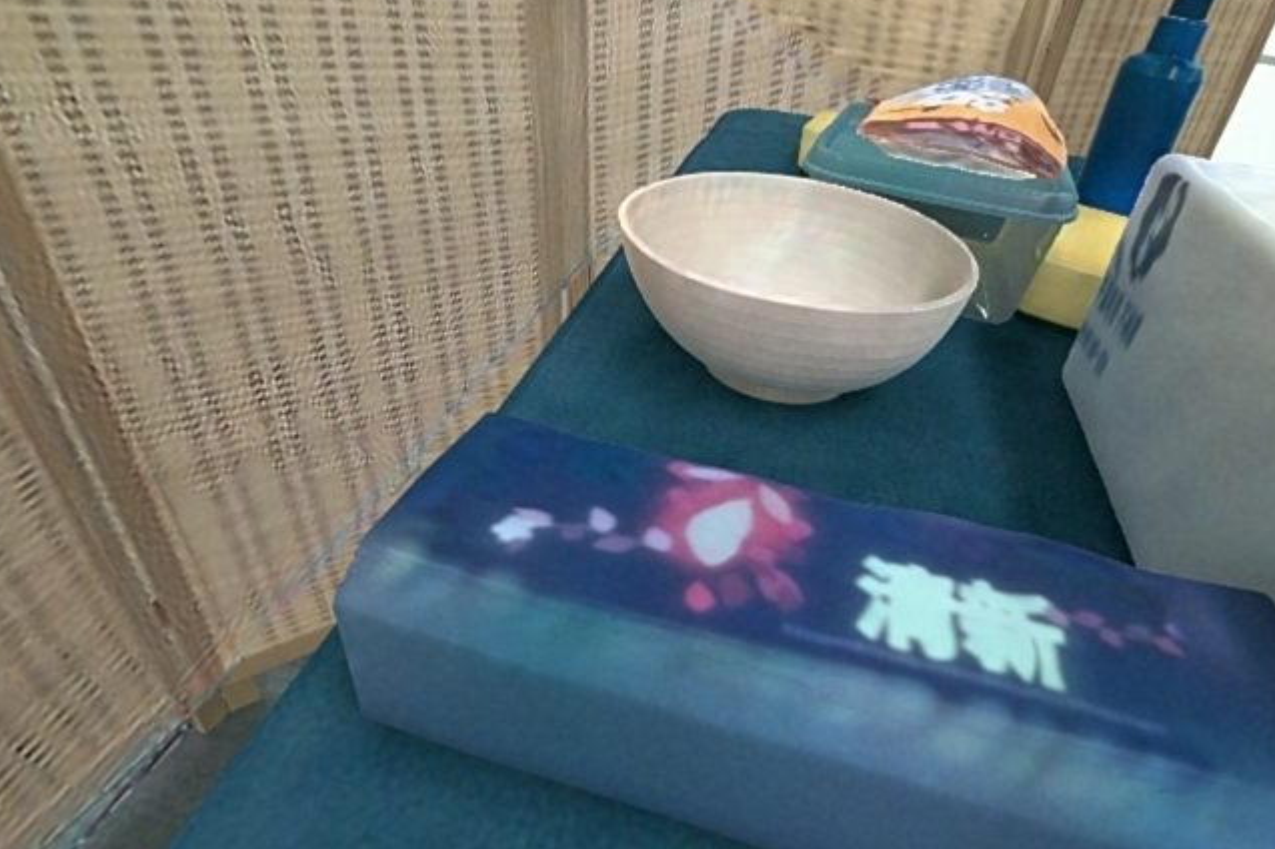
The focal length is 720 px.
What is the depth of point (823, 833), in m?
0.119
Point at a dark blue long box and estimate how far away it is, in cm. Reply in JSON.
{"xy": [1125, 761], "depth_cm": 10.4}
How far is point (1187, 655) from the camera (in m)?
0.120
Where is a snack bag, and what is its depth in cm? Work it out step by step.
Location: (979, 121)
Endpoints: (877, 106), (1062, 137)
Apparent span = √((1062 − 877)² + (137 − 106)²) = 188 px
Physical span ≈ 8.0 cm
Depth = focal length × physical span / apparent span = 720 × 8.0 / 188 = 30.6 cm
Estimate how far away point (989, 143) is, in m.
0.276
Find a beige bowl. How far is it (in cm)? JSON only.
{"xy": [859, 299], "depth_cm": 28.4}
